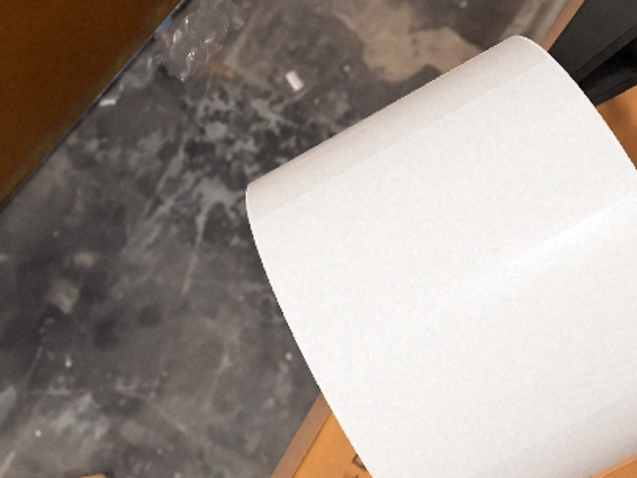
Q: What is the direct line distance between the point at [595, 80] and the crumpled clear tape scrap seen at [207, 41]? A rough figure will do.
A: 98 cm
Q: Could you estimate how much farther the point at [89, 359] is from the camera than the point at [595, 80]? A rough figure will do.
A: 94 cm
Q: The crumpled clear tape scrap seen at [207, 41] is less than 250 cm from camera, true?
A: yes
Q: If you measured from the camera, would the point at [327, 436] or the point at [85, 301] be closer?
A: the point at [327, 436]
